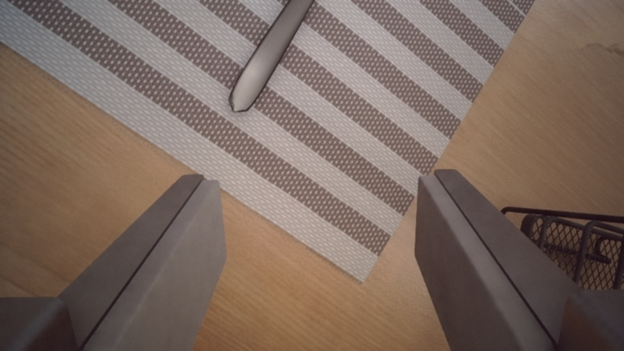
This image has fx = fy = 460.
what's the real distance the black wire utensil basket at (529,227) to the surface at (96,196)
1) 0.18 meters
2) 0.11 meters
1
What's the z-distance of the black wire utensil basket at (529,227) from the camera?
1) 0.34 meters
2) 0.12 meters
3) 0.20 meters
3
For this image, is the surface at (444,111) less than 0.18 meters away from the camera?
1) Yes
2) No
2
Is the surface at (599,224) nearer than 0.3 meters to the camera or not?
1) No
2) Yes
2
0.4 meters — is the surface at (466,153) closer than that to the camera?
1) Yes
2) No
1
